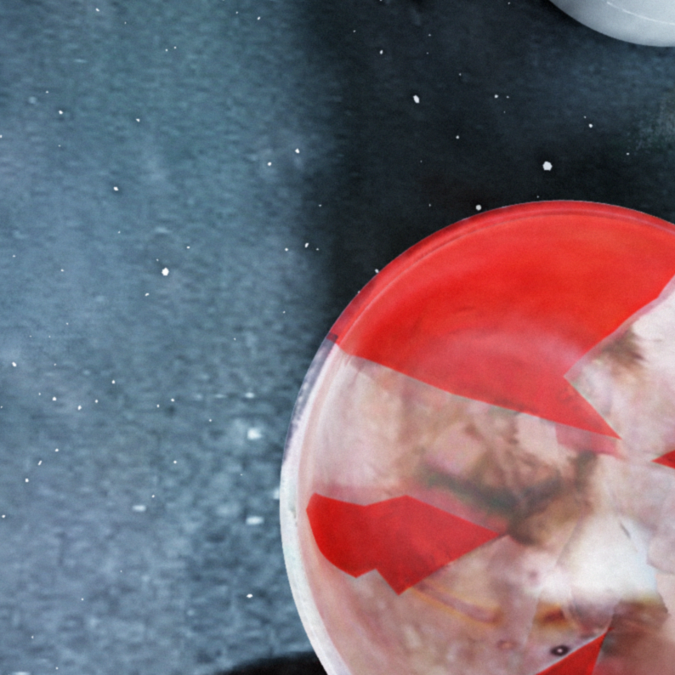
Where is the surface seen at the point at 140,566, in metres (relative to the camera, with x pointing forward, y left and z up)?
(0.224, 0.055, -0.064)

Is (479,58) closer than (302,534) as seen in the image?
No

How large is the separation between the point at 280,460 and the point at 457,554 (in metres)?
0.057

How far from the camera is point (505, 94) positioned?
250mm

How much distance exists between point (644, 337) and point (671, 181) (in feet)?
0.226

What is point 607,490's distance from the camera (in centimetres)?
22.7

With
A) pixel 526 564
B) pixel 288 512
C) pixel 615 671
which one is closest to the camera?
pixel 288 512

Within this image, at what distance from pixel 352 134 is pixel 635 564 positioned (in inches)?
5.93

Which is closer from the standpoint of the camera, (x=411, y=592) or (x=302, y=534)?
(x=302, y=534)

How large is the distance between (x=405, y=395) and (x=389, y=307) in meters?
0.041

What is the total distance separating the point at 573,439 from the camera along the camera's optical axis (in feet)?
0.750

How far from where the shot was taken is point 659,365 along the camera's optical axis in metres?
0.217

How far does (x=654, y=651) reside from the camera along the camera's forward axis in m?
0.201

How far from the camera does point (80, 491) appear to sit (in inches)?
8.84

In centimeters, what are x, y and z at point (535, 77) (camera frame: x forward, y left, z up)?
(25.2, -6.4, 8.4)

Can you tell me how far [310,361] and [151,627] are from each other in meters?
0.087

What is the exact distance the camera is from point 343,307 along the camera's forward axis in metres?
0.238

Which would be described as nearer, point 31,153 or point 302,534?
point 302,534

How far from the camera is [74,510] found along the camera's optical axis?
22.4cm

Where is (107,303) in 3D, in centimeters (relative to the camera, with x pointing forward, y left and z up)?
(23.0, 6.7, 1.0)

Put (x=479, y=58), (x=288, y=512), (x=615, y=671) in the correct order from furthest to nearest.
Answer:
(x=479, y=58) → (x=615, y=671) → (x=288, y=512)

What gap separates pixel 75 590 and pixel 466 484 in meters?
0.113

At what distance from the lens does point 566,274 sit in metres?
0.206
